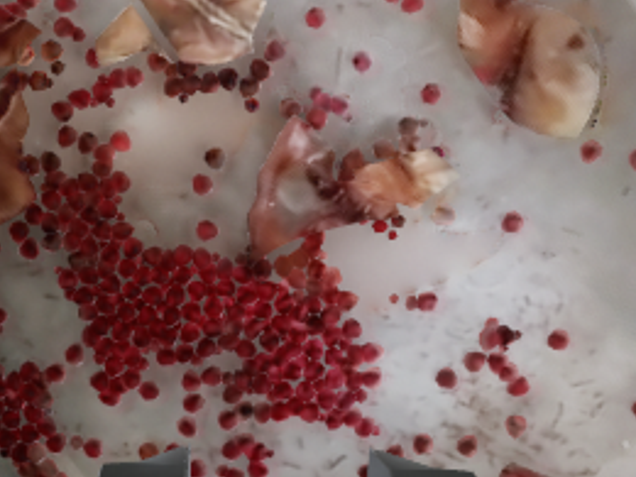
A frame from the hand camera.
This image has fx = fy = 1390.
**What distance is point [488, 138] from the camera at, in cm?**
30.5 cm

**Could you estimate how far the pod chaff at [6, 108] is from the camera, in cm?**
29.7 cm

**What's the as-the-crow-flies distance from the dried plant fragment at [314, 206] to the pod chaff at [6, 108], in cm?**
7.0 cm

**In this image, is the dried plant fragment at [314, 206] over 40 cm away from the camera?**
no

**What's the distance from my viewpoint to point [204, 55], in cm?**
29.4 cm

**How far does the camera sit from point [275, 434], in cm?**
31.2 cm

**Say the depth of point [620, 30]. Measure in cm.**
30.2 cm

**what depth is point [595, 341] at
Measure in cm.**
31.0 cm

